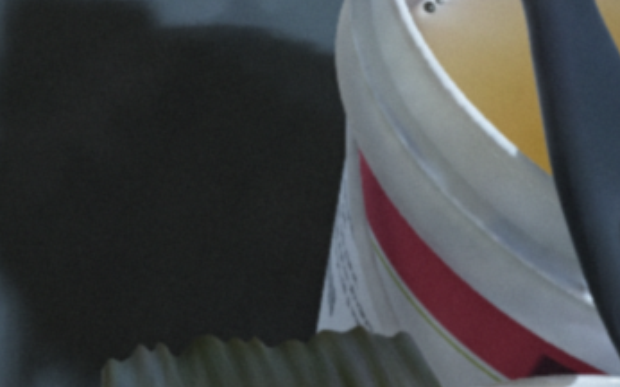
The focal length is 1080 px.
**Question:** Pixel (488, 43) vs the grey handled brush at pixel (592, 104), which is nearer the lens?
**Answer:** the grey handled brush at pixel (592, 104)

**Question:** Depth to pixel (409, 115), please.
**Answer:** ~23.4 cm

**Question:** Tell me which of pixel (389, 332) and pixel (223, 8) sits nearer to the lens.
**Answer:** pixel (389, 332)

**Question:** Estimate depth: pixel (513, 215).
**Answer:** ~21.9 cm

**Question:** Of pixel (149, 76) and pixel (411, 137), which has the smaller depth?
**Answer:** pixel (411, 137)

